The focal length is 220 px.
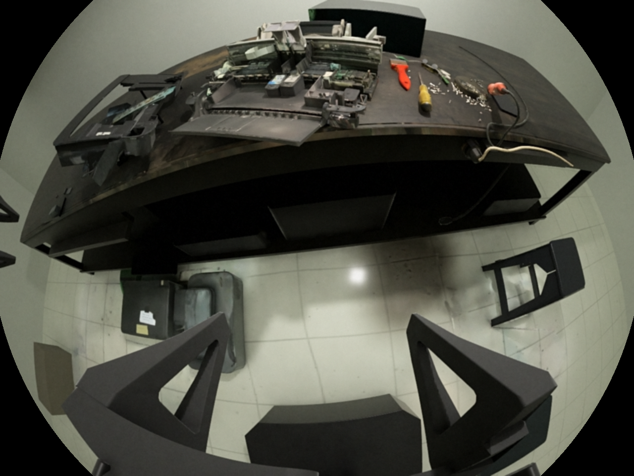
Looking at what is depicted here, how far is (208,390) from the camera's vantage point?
0.08 meters

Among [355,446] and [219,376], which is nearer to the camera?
[219,376]

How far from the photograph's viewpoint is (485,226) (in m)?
0.89

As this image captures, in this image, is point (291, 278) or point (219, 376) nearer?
point (219, 376)

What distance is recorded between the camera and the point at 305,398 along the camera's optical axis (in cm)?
79.5

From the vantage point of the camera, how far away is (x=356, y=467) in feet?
1.53

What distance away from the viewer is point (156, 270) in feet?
3.06

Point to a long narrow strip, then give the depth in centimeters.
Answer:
(127, 113), 38.7 centimeters

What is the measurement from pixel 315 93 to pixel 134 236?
1294 millimetres

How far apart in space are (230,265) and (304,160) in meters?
0.79

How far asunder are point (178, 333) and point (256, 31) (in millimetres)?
1472

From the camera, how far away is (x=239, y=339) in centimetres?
87.3

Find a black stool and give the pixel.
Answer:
(550,254)

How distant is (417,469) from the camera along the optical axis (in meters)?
0.43

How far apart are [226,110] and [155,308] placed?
3.163ft

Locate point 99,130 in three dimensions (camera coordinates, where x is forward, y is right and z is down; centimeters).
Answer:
(26.8, -44.8, -22.2)

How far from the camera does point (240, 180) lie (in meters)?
0.50

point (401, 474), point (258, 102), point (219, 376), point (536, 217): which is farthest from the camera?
point (536, 217)

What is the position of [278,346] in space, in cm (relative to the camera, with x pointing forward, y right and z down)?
(89.8, -16.8, 47.4)
